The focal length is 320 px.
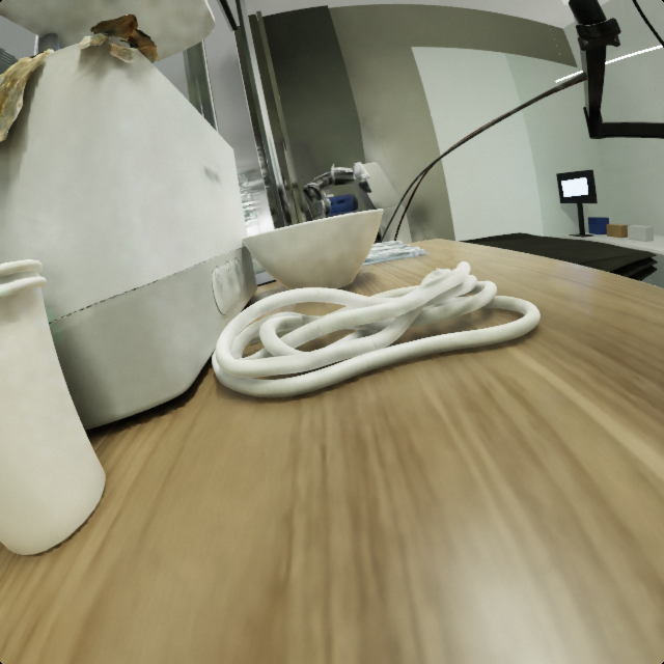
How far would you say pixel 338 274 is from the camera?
0.241 meters

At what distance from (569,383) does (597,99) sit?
0.458m

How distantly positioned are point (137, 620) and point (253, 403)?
0.079 metres

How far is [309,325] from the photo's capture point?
11.8 centimetres

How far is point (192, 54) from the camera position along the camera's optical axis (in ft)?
3.058

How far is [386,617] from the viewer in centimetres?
3.4

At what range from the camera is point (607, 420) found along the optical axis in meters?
0.056

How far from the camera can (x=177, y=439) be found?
0.092 m

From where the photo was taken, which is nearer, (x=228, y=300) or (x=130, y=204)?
(x=130, y=204)

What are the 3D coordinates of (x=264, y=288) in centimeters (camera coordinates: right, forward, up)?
(-7.3, 34.1, 4.6)

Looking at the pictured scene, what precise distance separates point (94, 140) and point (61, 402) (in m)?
0.082

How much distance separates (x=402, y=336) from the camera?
0.135 meters

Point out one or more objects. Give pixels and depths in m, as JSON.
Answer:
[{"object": "white rope", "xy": [443, 294], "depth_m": 0.124}, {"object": "withered plant", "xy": [130, 28], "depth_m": 0.065}, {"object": "white bowl", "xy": [340, 255], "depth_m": 0.227}]

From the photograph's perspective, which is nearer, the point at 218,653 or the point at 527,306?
the point at 218,653

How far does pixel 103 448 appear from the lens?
9.1cm

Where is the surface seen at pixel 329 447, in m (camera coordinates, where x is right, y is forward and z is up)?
(-0.001, 0.077, -0.029)

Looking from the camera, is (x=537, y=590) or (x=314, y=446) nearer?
(x=537, y=590)

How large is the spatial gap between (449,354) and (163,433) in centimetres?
10.4
